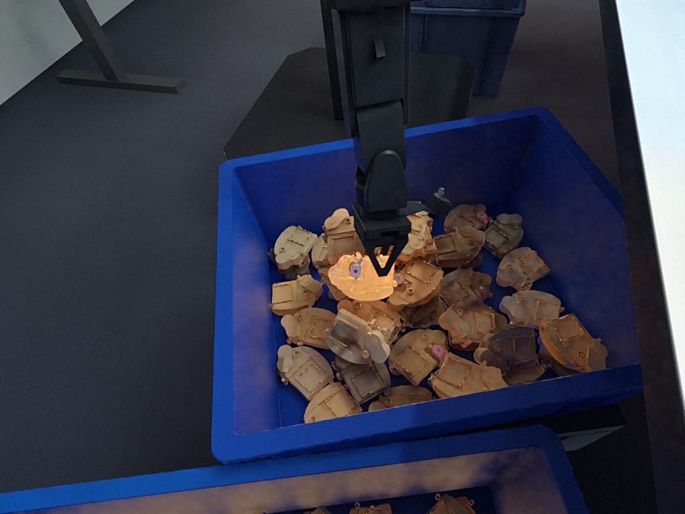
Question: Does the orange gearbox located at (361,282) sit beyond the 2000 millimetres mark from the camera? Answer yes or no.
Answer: No.

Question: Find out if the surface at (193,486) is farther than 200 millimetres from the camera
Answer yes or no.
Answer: Yes.

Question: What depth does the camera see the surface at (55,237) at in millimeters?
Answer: 1278 millimetres.

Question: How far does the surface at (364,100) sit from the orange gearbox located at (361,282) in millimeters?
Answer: 275 millimetres.

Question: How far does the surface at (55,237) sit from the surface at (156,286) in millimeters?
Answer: 445 millimetres.

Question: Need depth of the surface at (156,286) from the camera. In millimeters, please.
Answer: 1128 millimetres.

